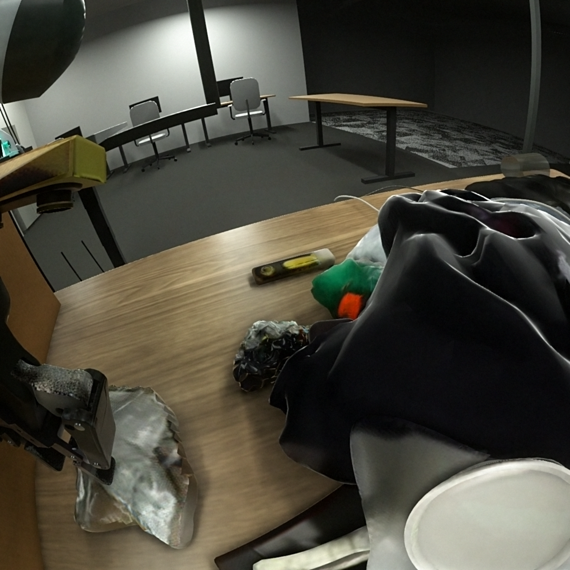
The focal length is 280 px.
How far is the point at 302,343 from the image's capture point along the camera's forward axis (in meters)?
0.226

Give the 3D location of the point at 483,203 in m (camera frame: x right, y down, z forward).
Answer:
(0.174, -0.072, 0.197)

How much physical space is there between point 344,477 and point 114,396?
0.188 meters

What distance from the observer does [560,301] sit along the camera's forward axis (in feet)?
0.317

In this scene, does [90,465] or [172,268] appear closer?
[90,465]

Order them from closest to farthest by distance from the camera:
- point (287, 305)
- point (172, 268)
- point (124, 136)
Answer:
1. point (287, 305)
2. point (172, 268)
3. point (124, 136)

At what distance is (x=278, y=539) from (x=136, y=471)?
0.357 ft

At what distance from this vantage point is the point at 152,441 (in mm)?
172

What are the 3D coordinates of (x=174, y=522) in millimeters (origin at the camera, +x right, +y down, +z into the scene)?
(-76, 163, 134)

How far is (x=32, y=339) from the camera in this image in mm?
255

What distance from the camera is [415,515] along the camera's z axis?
0.077m

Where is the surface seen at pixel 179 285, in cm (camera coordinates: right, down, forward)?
(-14.3, 0.0, 36.3)

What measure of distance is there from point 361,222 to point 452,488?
1.352ft

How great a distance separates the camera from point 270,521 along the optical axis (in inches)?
5.85

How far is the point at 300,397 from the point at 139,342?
0.212m

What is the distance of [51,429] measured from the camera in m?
0.093

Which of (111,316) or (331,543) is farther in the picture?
(111,316)

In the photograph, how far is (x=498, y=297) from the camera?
0.314 ft

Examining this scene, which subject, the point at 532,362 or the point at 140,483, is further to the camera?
the point at 140,483

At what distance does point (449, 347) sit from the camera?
114mm

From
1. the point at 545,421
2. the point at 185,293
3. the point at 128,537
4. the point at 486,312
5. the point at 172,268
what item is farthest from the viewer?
the point at 172,268

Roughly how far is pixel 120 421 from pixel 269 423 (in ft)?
0.393

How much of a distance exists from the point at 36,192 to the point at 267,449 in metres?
0.228
